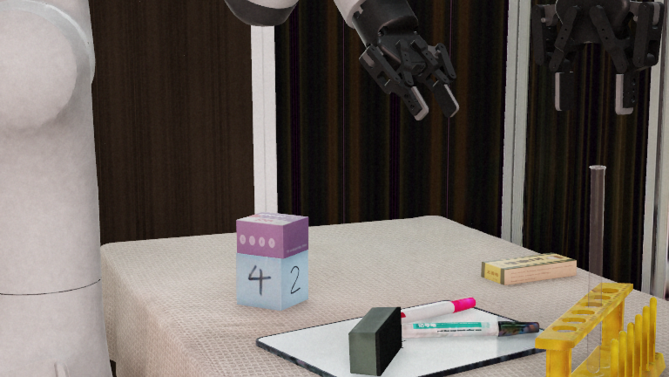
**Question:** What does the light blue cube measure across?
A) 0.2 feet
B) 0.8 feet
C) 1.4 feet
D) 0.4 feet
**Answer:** A

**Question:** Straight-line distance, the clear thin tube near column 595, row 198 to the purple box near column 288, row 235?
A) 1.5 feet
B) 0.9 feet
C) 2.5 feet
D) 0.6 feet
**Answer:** A

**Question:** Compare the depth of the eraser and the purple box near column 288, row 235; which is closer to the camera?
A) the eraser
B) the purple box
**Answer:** A

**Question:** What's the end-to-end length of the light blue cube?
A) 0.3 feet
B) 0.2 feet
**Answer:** A

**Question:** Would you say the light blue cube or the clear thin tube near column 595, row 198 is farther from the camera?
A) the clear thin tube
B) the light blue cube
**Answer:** B

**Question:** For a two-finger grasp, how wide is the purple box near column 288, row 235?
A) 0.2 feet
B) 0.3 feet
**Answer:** B

